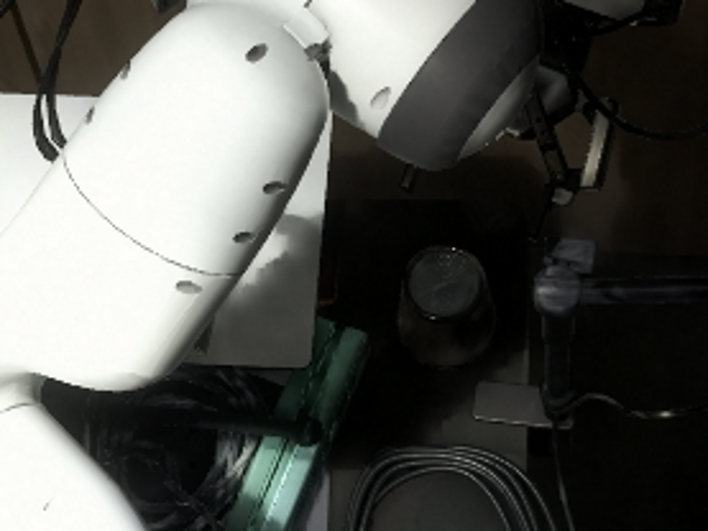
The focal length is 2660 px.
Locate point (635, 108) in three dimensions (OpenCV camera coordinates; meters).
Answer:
(0.264, -0.147, 2.487)

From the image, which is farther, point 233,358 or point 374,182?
point 374,182

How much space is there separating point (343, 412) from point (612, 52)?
0.698 meters

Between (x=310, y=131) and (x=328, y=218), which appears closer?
(x=310, y=131)

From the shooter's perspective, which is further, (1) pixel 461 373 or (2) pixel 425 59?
(1) pixel 461 373

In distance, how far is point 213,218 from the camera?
1275mm

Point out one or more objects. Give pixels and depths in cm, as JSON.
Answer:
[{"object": "metal cup", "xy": [458, 305], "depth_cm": 176.7}]

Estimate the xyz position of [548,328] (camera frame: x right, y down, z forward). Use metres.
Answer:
(0.120, 0.039, 1.637)

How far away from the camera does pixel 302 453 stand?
1753 mm

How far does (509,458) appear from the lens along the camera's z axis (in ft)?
5.896

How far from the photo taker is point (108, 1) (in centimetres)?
237.1

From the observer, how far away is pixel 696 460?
2.727m

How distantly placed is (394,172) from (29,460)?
1.349 metres

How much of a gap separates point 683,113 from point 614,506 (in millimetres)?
452

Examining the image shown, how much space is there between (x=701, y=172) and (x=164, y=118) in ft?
4.644

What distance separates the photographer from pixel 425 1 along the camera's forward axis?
130.4cm

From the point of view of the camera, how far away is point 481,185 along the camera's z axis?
2.683 m

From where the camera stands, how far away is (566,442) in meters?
1.825
